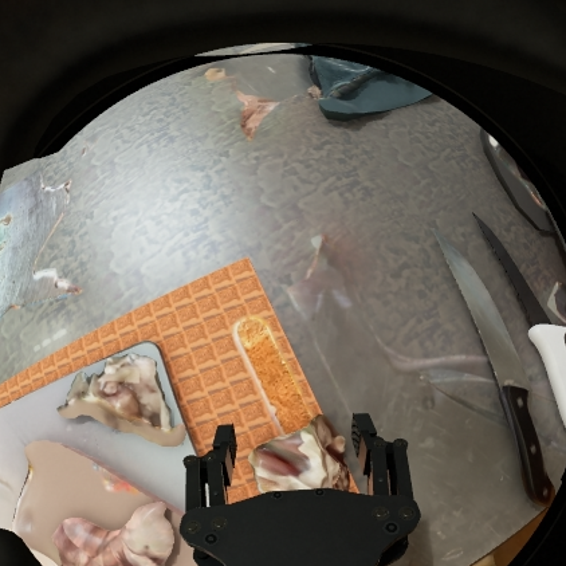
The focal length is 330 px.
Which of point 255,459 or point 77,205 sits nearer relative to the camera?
point 255,459

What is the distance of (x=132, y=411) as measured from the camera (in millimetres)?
241

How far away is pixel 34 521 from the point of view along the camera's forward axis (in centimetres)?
19.3

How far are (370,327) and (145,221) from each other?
0.847 feet

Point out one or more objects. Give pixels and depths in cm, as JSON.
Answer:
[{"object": "white handled knife", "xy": [541, 329], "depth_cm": 27.3}, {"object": "dark handled steel knife", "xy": [479, 299], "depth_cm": 29.8}]

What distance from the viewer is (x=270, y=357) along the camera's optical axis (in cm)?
28.3

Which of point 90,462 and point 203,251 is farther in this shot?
point 203,251

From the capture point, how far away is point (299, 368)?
0.917 feet

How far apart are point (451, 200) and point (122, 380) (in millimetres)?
396

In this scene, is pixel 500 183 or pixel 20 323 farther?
pixel 500 183

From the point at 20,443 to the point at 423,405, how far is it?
41.7 cm

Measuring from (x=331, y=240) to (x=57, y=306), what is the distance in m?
0.304

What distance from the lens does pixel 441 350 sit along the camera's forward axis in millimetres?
286

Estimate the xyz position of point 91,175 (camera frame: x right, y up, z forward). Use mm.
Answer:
(-244, 149, 364)

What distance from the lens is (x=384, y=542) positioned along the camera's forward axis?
0.081 m

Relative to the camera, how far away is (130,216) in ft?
1.109

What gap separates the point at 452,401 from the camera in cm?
26.9

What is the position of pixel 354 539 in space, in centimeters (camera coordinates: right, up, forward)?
(2.5, -8.5, 8.4)
